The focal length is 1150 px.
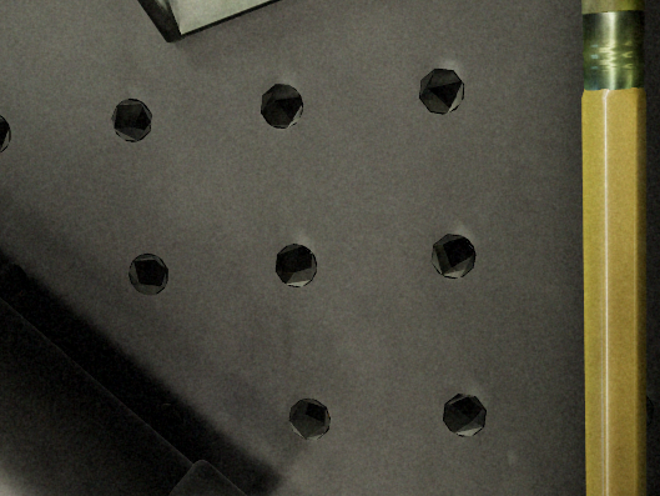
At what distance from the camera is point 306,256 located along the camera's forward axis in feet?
0.628

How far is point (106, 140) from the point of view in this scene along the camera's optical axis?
0.189 m

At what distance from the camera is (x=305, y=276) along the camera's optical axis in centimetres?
18.7

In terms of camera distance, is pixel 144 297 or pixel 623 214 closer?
pixel 623 214

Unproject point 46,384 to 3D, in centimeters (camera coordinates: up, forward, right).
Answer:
(-2.0, 16.4, -4.1)

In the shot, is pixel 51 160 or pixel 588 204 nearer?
pixel 588 204

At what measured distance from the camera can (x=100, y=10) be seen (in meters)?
0.187

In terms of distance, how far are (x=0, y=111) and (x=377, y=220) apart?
0.218 feet

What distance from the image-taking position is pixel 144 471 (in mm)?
161

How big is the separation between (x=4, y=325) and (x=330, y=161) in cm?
5.6

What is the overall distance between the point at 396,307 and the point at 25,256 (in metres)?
0.064

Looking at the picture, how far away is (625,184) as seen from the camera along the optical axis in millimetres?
149

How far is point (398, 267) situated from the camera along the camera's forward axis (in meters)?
0.181

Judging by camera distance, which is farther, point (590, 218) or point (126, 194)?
point (126, 194)

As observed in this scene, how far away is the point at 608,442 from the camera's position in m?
0.155

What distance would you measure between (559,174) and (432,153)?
0.020 metres

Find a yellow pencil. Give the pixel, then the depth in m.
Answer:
(604, 71), 0.147 m

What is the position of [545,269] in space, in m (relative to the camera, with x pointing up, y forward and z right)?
(-0.003, 0.176, 0.033)
